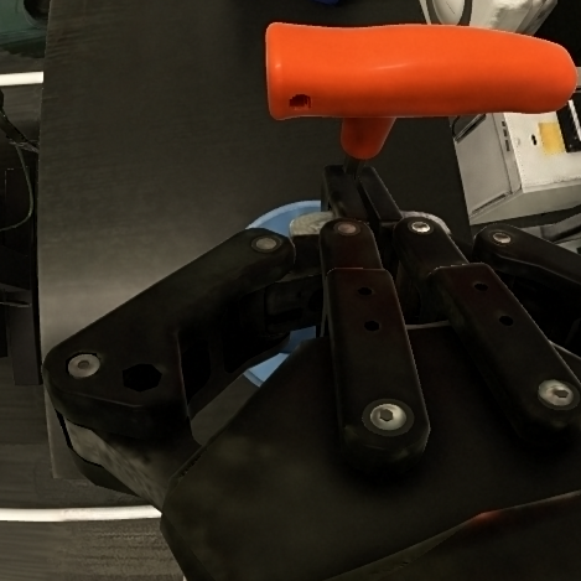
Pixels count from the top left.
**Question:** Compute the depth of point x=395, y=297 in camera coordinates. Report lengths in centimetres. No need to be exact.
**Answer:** 9 centimeters

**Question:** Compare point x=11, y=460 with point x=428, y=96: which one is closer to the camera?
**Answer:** Point x=428, y=96

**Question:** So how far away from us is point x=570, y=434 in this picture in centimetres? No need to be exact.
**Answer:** 7 centimeters

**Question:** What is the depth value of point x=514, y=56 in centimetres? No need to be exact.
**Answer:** 10 centimeters

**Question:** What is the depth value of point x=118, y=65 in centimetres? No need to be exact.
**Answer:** 37 centimeters

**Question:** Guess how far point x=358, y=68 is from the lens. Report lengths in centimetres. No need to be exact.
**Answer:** 10 centimeters

